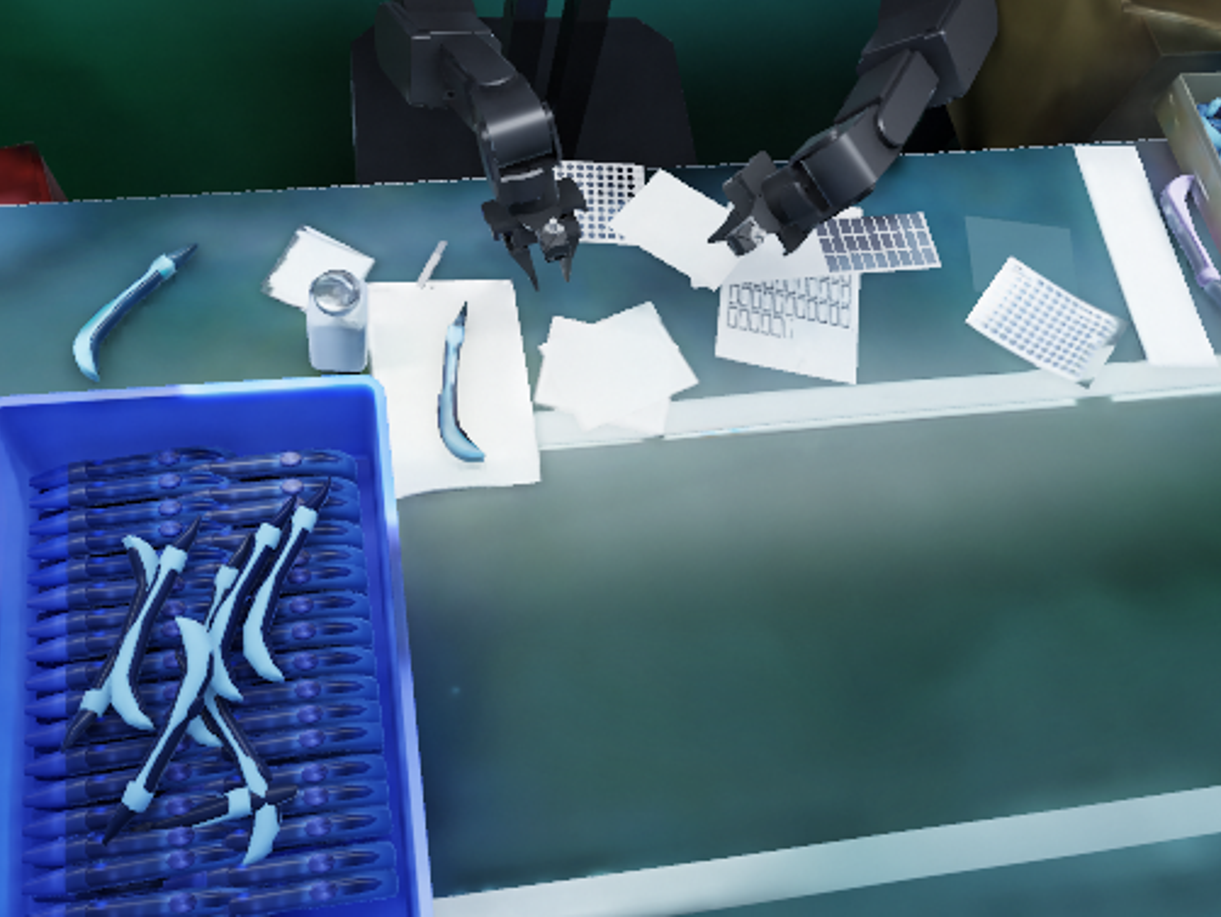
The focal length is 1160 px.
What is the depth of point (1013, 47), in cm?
181.2
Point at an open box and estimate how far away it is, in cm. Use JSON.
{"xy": [1188, 147], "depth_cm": 152.3}
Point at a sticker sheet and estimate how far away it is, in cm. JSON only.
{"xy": [1064, 349], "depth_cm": 138.5}
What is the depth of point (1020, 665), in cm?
123.1
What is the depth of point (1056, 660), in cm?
123.8
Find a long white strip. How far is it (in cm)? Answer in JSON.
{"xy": [1141, 249], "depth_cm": 147.6}
